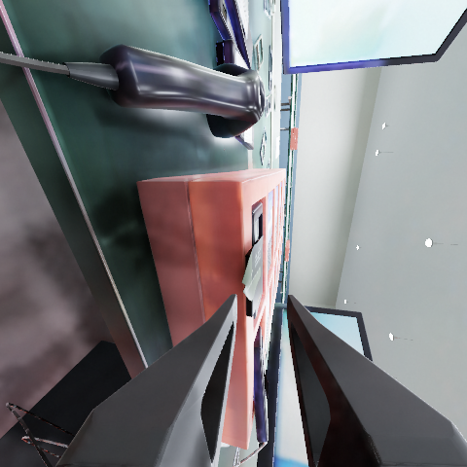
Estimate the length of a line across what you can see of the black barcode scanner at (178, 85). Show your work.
Actual span ≈ 13.2 cm
Edges: (98, 60), (263, 112)
Apparent span = √((263 − 98)² + (112 − 60)²) = 173 px
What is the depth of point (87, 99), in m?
0.10
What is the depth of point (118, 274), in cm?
12.0
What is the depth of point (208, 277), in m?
0.14
